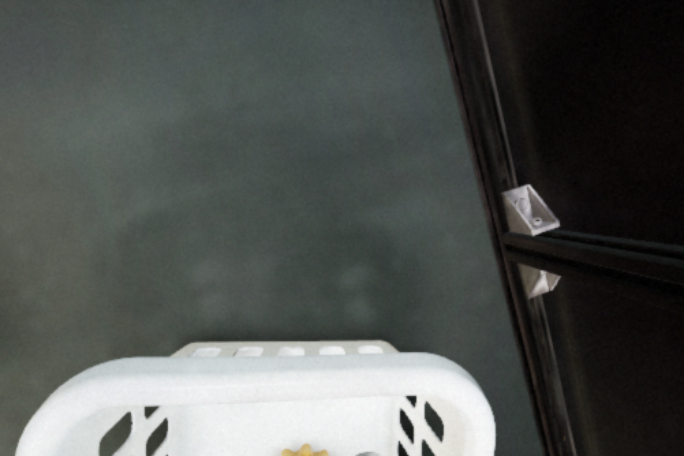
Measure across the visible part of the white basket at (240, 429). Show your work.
Physical size ≈ 19.1 cm
Opposite edges: (20, 438), (495, 438)
Size in pixels = 495 − 20 = 475 px
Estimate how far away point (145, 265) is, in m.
0.246
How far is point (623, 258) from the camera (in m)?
0.165
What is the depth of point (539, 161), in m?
0.240
